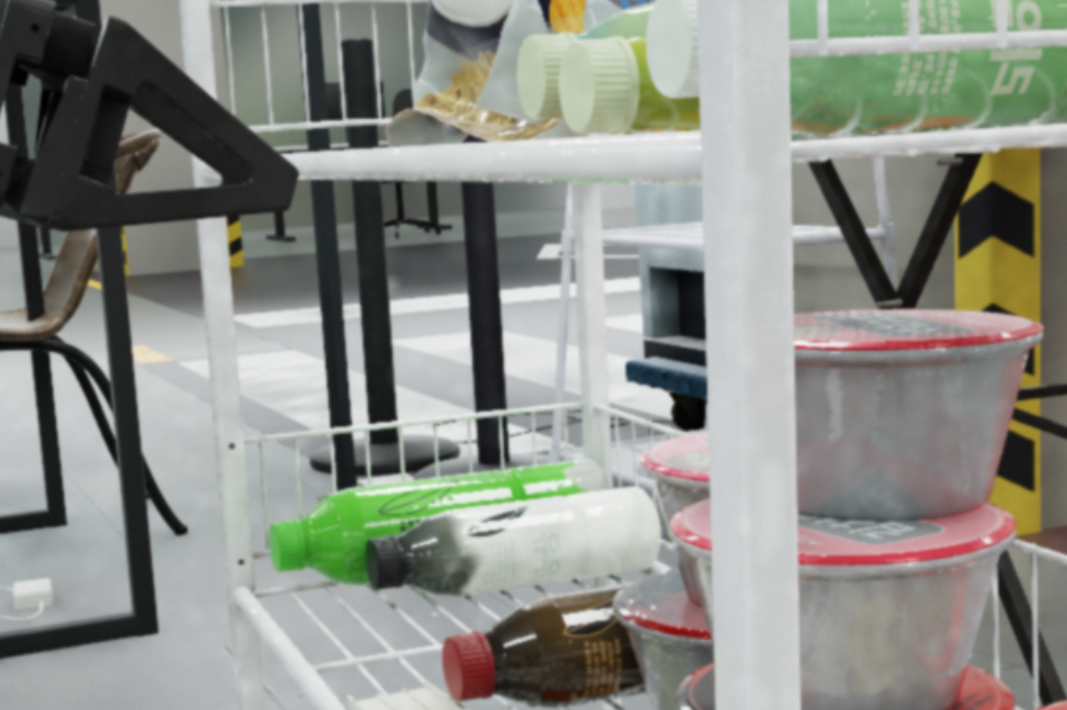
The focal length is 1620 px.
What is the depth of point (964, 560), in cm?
53.2
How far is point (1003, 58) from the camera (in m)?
0.485
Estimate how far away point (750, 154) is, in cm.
34.4
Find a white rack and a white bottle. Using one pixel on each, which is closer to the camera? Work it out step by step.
White rack: pixel (751, 321), depth: about 34.9 cm
White bottle: pixel (609, 540), depth: about 99.1 cm
Compare the depths: 34.9 < 99.1
Answer: white rack
